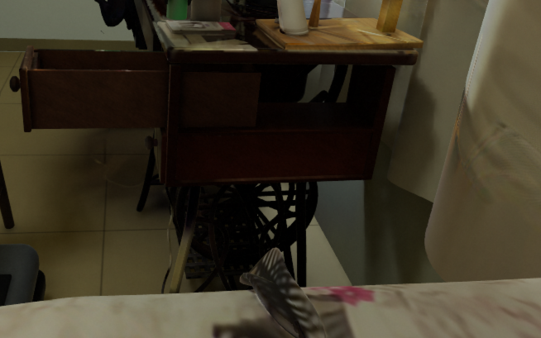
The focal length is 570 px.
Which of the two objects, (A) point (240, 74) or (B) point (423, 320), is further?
(A) point (240, 74)

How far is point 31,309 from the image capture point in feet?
1.286

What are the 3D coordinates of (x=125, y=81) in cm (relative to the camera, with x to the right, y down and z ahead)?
(-21.3, -12.9, 81.5)

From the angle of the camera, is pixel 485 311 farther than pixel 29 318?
Yes

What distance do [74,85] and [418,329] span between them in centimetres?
59.1

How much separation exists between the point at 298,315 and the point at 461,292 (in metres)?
0.142

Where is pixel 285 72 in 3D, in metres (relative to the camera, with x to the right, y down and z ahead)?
(0.032, -0.212, 1.237)

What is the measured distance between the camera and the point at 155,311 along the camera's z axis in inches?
15.75

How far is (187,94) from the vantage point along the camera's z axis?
0.851 metres

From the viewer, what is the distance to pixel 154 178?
1.712 meters

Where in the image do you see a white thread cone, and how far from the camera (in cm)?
[286,12], 86.5 cm

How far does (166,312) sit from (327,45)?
0.564m

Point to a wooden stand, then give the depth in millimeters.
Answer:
[324, 31], 919 millimeters

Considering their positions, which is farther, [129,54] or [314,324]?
[129,54]

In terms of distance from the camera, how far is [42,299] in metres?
1.265

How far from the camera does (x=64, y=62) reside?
0.872 metres

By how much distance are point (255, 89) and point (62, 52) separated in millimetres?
307

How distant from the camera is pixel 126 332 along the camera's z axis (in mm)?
377

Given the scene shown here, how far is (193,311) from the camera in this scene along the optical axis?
40.4 centimetres
